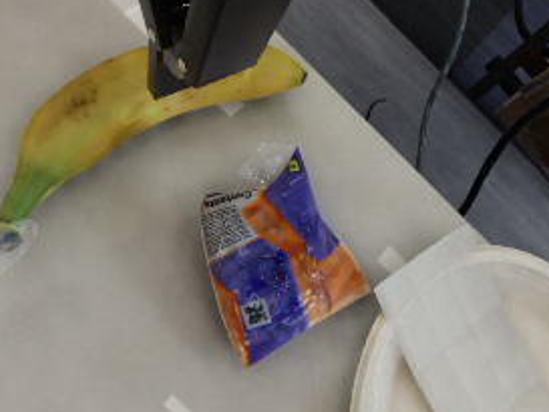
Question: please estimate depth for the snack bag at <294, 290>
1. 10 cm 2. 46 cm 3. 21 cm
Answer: 3. 21 cm

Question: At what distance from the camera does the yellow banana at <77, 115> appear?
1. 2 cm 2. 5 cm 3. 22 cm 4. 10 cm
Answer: 3. 22 cm

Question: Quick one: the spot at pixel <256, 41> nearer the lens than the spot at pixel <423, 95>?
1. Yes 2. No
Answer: 1. Yes

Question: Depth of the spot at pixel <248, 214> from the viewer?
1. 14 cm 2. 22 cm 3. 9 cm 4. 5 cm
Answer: 2. 22 cm

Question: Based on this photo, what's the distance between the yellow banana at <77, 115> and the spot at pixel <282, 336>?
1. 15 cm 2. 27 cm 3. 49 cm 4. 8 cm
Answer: 1. 15 cm

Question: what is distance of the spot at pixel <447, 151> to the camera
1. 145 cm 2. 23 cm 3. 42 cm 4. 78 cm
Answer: 1. 145 cm

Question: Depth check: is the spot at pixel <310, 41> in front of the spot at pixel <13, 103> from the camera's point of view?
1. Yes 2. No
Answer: 2. No

